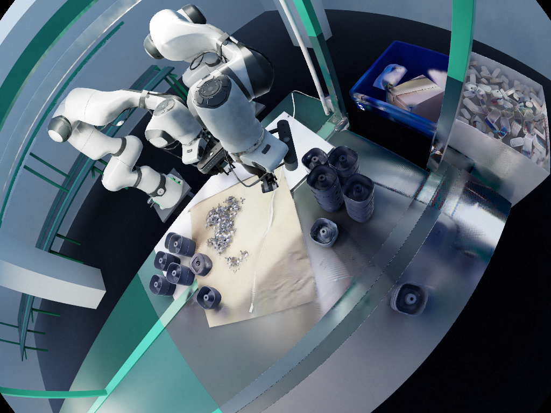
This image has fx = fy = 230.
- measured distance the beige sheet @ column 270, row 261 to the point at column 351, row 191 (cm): 36
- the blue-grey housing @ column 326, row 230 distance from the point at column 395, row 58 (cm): 110
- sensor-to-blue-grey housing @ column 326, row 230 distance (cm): 71
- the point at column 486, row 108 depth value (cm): 56
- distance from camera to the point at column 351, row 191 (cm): 63
